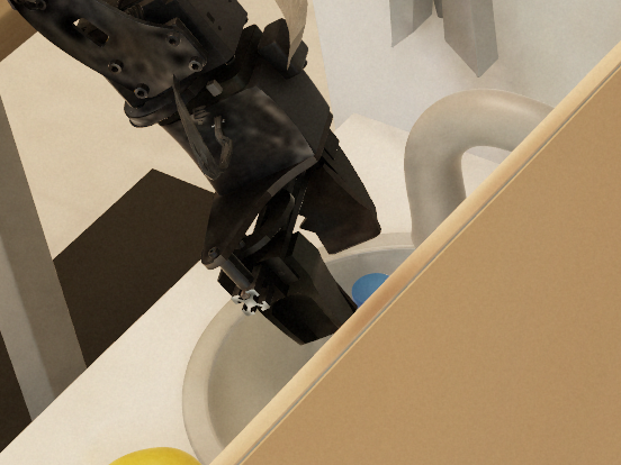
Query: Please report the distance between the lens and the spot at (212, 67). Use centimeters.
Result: 68.5 centimetres
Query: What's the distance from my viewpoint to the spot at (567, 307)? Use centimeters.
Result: 43.8 centimetres
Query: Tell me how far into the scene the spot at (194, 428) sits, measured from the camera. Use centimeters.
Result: 78.2 centimetres
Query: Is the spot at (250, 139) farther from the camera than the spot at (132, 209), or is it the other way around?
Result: the spot at (132, 209)
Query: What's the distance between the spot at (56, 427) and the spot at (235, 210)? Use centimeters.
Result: 14.1 centimetres
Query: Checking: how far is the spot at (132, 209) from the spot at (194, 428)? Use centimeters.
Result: 88.0 centimetres
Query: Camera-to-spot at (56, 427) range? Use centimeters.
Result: 79.6 centimetres
